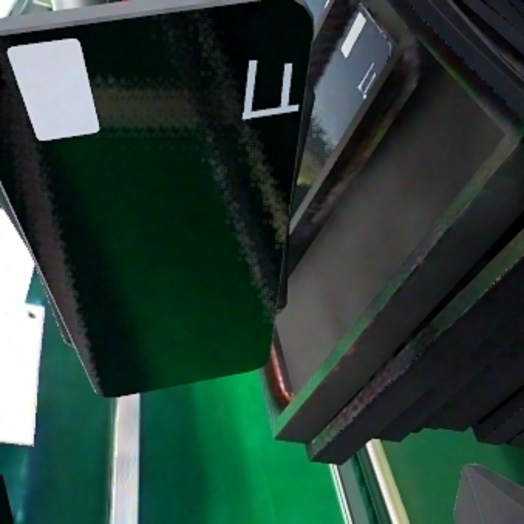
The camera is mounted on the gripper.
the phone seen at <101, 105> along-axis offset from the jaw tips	43 millimetres
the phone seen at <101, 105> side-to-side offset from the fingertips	left by 28 millimetres
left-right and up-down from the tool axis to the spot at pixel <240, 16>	right by 2 millimetres and up by 85 millimetres
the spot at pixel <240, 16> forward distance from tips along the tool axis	40 millimetres
